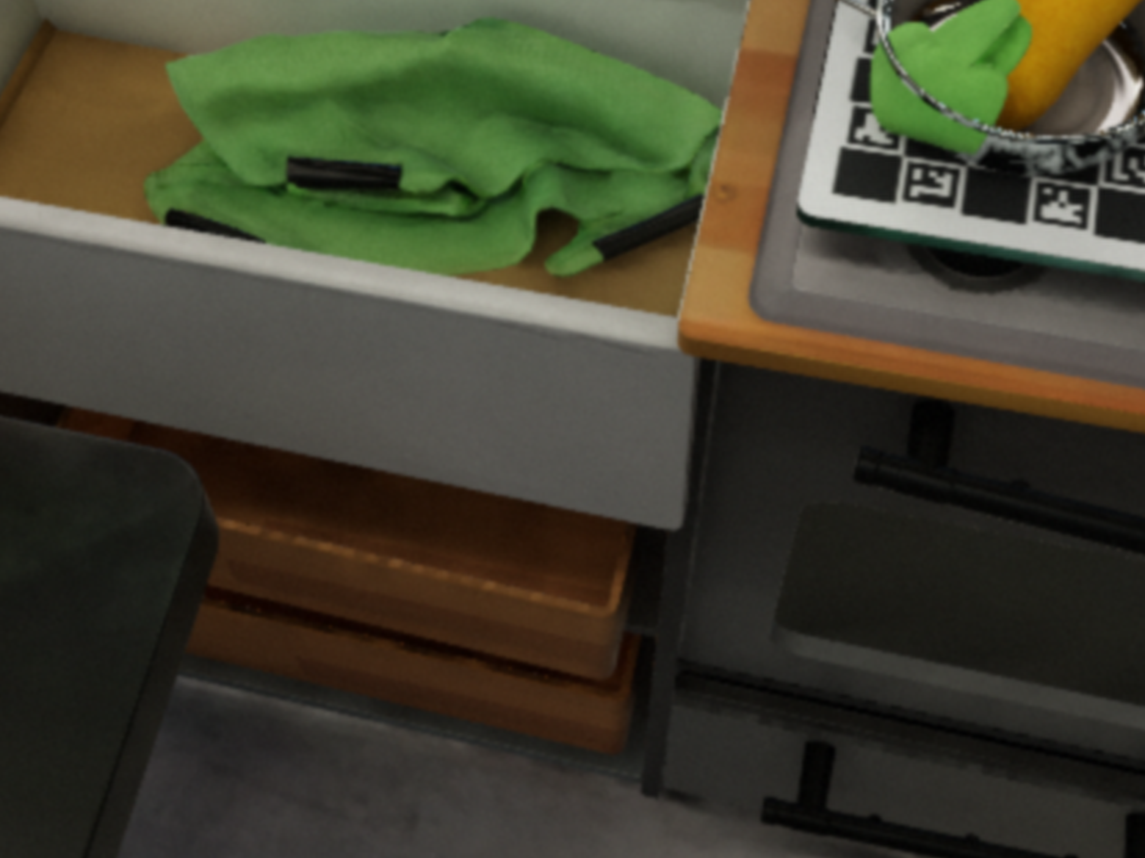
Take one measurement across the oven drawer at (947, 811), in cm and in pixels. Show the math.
Real size: about 5.0 cm
Edges: (938, 857), (959, 761)
Apparent size = sqrt((959 - 938)^2 + (857 - 761)^2) = 98 px
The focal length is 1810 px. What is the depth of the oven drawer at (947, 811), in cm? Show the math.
Distance = focal length * real size / apparent size = 1810 * 5.0 / 98 = 92.3 cm
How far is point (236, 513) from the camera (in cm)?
98.1
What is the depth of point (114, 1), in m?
0.819
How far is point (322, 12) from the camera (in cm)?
78.6
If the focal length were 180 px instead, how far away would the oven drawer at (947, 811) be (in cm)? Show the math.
Distance = focal length * real size / apparent size = 180 * 5.0 / 98 = 9.2 cm
